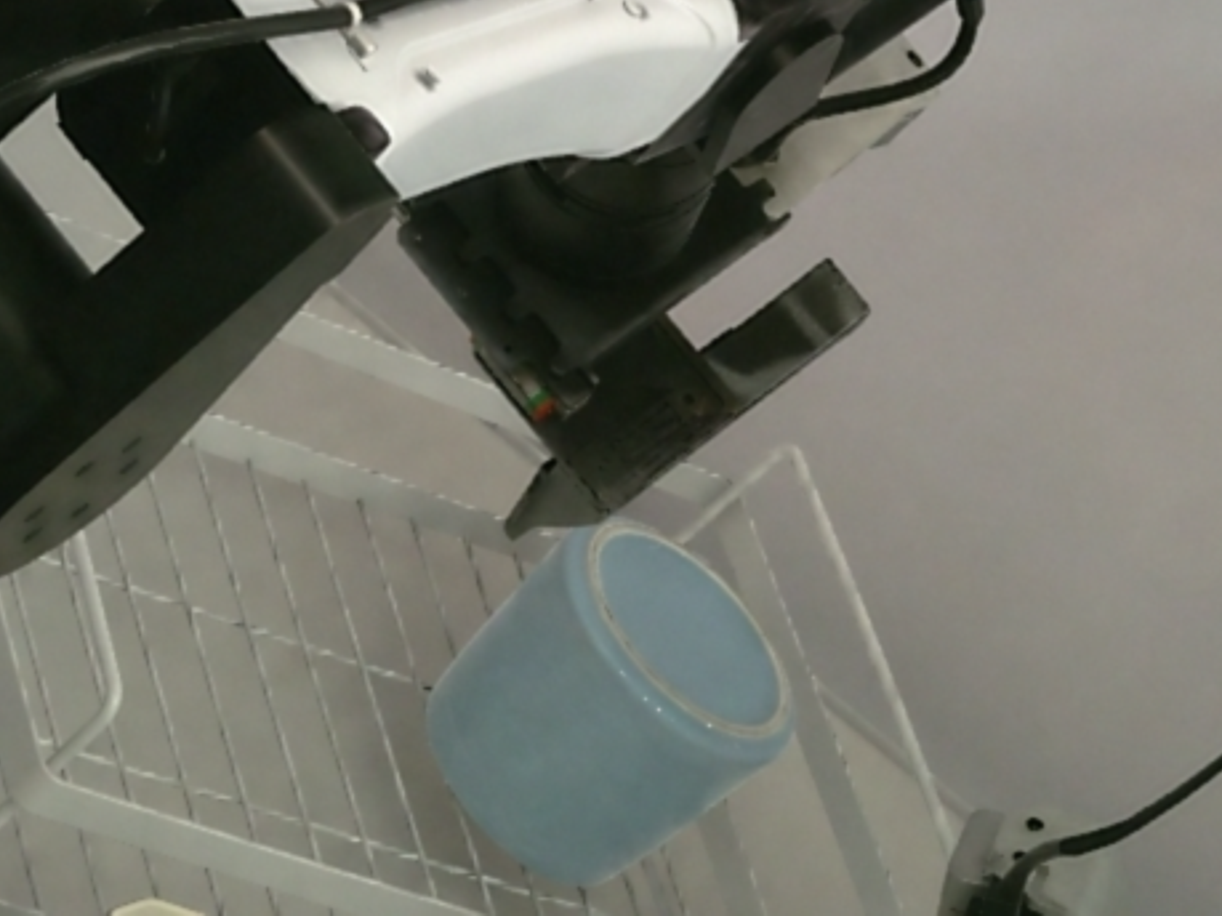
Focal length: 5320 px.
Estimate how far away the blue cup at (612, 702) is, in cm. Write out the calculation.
Real span ~ 12.4 cm
Opposite edges: (484, 831), (730, 586)
Span in the image = sqrt((730 - 484)**2 + (831 - 586)**2) = 347 px
Depth = focal length * real span / span in the image = 5320 * 12.4 / 347 = 190.1 cm
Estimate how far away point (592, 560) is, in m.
1.79
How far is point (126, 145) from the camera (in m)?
1.15
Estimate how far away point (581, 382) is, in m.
1.45
